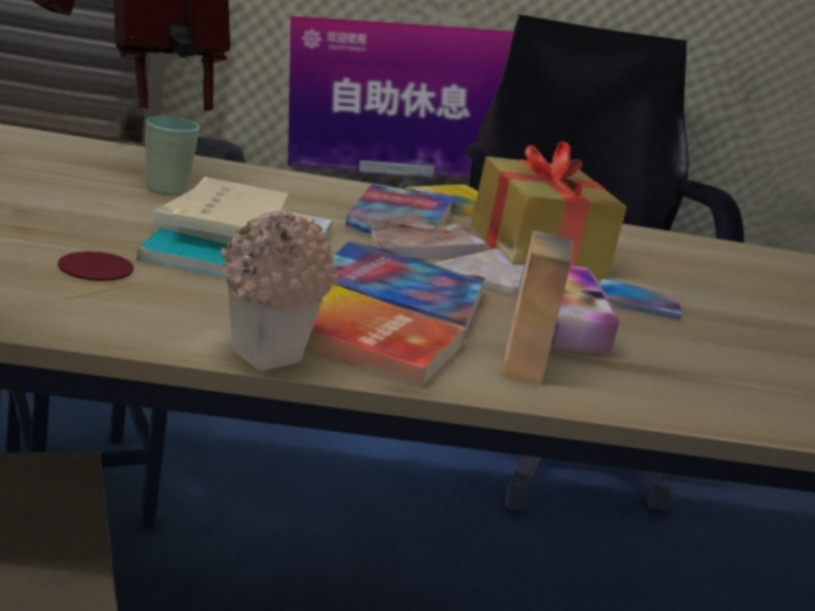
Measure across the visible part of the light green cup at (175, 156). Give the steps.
Actual span ≈ 7.0 cm
Edge pixels: (145, 153), (193, 159)
Apparent span = sqrt((193 - 145)^2 + (159 - 153)^2) = 48 px
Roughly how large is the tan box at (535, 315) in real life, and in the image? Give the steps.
Actual span ≈ 17.2 cm
Edge pixels: (521, 380), (554, 235)
Apparent span = sqrt((554 - 521)^2 + (380 - 235)^2) = 149 px
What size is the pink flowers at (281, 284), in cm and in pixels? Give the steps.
Actual span ≈ 17.0 cm
Edge pixels: (273, 211), (291, 363)
Apparent span = sqrt((291 - 273)^2 + (363 - 211)^2) = 153 px
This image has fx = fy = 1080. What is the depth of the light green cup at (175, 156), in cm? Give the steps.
Depth = focal length * actual span / apparent span = 1080 * 7.0 / 48 = 157.5 cm
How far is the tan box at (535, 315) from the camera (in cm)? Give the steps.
Depth = focal length * actual span / apparent span = 1080 * 17.2 / 149 = 124.7 cm
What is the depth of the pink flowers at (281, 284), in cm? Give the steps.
Depth = focal length * actual span / apparent span = 1080 * 17.0 / 153 = 120.0 cm
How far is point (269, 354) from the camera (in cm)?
113.5
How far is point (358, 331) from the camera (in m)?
1.223
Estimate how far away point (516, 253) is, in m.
1.578
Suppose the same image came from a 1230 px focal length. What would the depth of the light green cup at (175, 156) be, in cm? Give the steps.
Depth = focal length * actual span / apparent span = 1230 * 7.0 / 48 = 179.4 cm
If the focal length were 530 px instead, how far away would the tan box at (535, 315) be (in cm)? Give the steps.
Depth = focal length * actual span / apparent span = 530 * 17.2 / 149 = 61.2 cm
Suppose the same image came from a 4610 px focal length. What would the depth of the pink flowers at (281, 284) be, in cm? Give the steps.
Depth = focal length * actual span / apparent span = 4610 * 17.0 / 153 = 512.2 cm
